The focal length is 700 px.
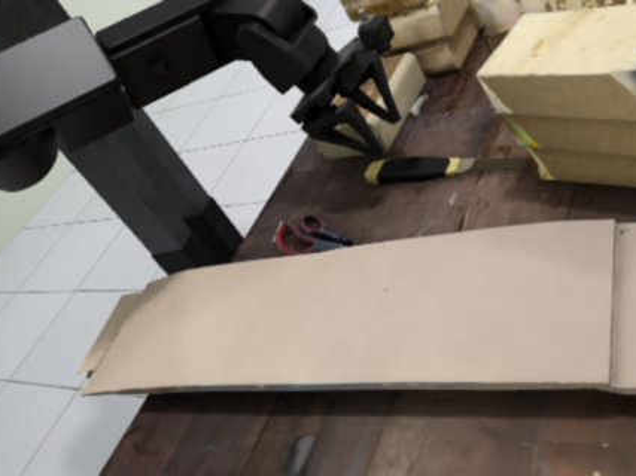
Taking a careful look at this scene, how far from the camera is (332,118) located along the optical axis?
0.73 m

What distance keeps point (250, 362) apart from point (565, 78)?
1.217ft

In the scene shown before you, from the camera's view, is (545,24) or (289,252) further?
(289,252)

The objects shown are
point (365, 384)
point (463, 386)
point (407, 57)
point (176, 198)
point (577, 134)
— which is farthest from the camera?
point (176, 198)

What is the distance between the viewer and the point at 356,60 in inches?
29.88

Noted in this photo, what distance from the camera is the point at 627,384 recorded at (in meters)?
0.48

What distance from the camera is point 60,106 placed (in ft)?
2.16

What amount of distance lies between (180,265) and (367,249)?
68.5cm

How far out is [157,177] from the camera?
1.30 metres

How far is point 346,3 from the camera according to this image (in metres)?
0.94

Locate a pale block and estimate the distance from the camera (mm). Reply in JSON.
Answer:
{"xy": [572, 61], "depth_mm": 566}

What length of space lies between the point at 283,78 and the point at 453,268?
10.84 inches

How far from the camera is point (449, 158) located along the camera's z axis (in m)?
0.80

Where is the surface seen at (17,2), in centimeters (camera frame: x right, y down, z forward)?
(-46.5, -36.5, 109.4)

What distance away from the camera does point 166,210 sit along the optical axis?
125.6cm

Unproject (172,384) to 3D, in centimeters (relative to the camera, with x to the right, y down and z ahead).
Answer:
(-14.4, 14.5, 69.7)

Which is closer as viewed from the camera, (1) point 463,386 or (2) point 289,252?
(1) point 463,386

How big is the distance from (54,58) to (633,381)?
568 millimetres
